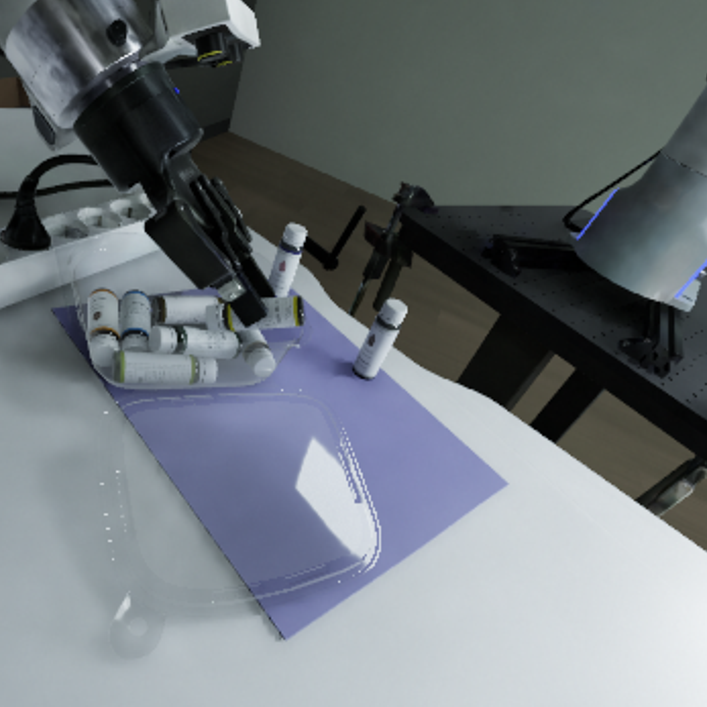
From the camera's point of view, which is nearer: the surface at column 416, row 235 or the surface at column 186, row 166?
The surface at column 186, row 166 is the nearer one.

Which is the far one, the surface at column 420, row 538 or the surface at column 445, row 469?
Looks like the surface at column 445, row 469.

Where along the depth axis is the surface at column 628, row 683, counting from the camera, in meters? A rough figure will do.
That's 0.36m.

